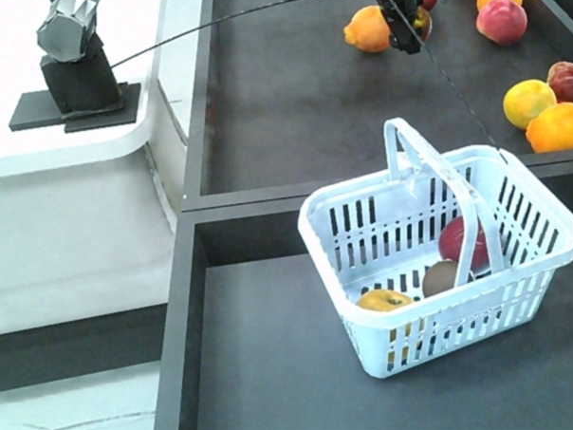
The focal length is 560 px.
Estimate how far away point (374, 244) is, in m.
0.801
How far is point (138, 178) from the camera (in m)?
1.144
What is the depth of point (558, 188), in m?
0.813
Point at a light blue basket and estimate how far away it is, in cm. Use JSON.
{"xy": [478, 198], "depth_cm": 50.3}
